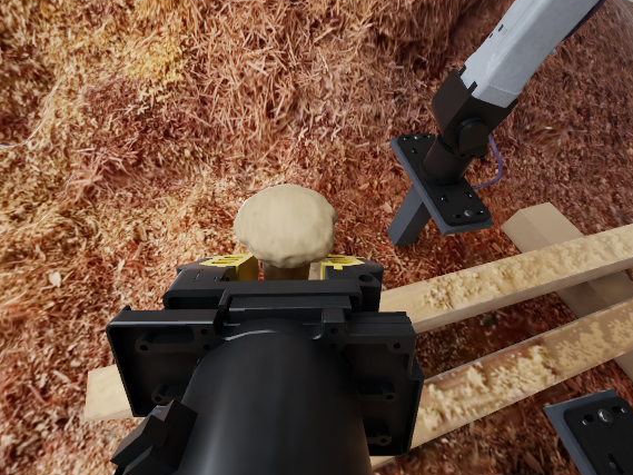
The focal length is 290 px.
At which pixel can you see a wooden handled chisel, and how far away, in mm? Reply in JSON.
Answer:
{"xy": [295, 216], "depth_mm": 136}

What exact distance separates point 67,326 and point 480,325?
730 mm

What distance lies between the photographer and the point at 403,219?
1.863 feet

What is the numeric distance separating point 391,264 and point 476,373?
308mm

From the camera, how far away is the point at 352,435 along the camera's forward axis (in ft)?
0.234

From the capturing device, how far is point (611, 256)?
0.416 metres

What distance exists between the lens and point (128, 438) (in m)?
0.059

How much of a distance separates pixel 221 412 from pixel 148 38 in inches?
31.02

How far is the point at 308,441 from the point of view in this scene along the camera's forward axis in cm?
6.2

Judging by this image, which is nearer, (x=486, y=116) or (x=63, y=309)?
(x=486, y=116)

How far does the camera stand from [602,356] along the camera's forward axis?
1.117ft

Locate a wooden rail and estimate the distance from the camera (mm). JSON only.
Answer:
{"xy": [523, 378], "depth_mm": 320}

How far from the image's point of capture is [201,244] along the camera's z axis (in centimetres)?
52.1

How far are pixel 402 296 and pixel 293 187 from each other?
0.256m

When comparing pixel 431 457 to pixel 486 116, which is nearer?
pixel 486 116

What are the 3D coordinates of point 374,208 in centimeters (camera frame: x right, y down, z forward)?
(13.3, -6.9, 67.5)

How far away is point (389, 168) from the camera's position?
0.675 metres

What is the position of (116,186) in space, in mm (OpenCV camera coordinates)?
(-423, -109, 580)

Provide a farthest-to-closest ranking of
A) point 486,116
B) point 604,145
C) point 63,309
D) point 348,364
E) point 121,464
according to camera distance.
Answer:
point 604,145
point 63,309
point 486,116
point 348,364
point 121,464
